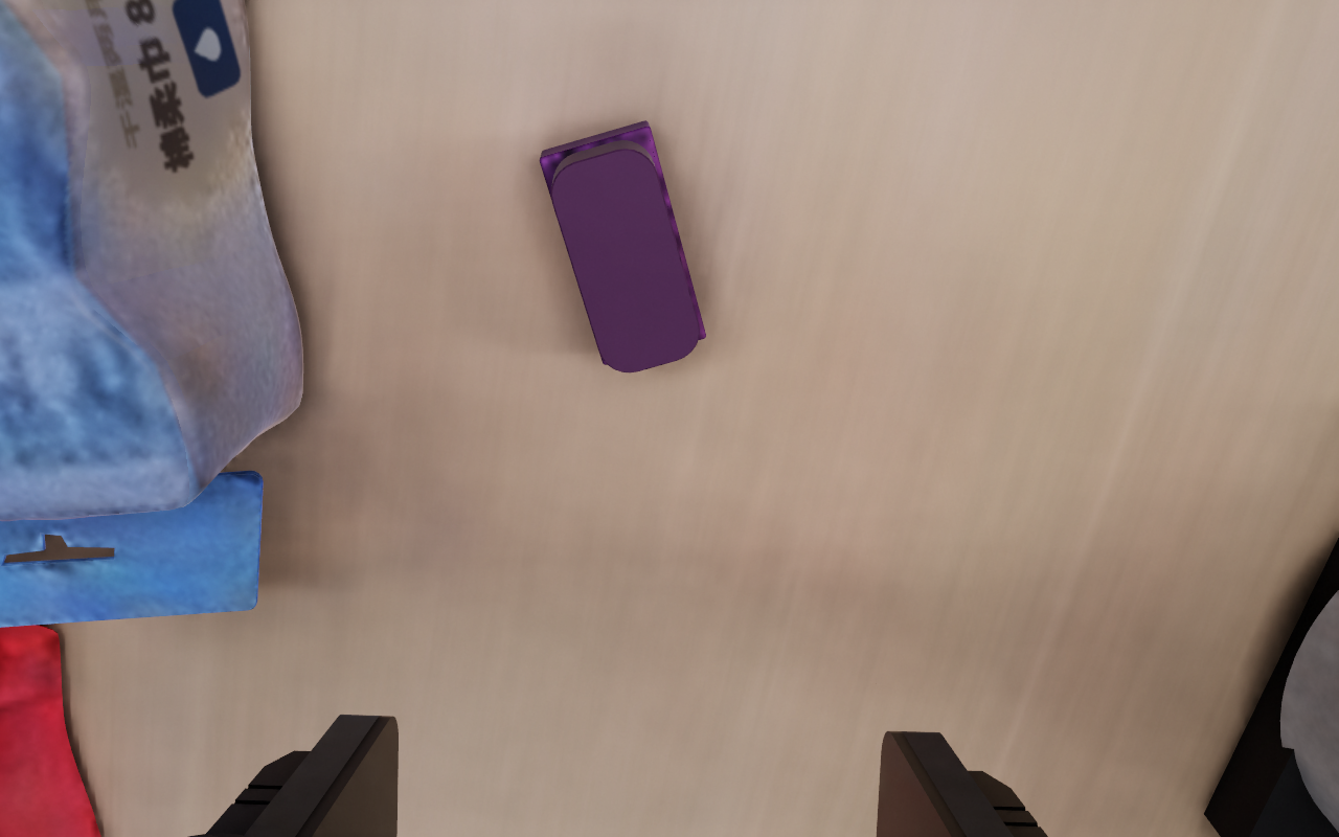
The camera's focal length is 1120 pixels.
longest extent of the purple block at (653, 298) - 6 cm
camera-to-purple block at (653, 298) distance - 30 cm
